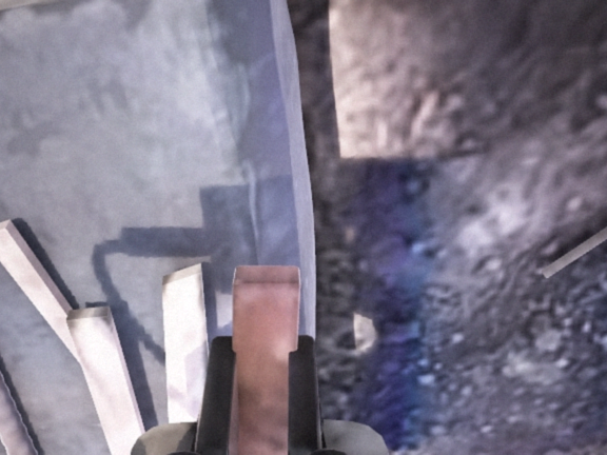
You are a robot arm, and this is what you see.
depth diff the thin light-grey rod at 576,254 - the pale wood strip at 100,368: 0.12 m
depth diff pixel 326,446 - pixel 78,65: -0.05 m
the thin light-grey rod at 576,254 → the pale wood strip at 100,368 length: 0.23 m
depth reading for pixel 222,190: 0.20 m
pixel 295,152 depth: 0.24 m
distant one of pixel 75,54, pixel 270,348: pixel 75,54
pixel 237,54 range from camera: 0.19 m
